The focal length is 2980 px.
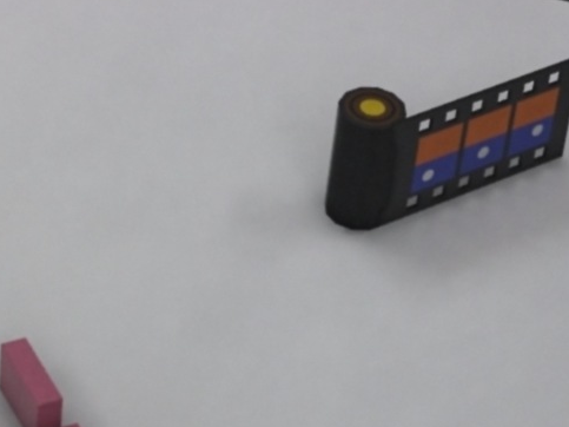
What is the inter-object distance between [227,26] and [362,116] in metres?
0.13

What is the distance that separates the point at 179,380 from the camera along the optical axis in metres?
1.02

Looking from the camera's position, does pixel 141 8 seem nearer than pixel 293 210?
No

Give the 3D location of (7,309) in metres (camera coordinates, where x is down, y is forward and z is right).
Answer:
(0.033, 1.038, -0.096)

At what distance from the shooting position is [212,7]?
3.879ft

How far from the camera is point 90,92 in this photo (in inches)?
44.64

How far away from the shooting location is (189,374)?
102.2 centimetres

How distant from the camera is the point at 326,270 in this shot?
1069 mm

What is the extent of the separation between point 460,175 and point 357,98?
57 millimetres

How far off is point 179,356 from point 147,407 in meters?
0.03

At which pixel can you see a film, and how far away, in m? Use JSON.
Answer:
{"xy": [435, 156], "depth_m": 1.084}

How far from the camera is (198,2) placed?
1.18 metres

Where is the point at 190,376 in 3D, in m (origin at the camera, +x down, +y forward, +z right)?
(0.056, 1.021, -0.032)

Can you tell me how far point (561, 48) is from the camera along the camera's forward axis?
118.4 cm

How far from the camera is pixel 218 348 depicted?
1033 millimetres

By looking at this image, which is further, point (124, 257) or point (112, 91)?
point (112, 91)

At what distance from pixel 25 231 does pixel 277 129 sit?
11.4 cm
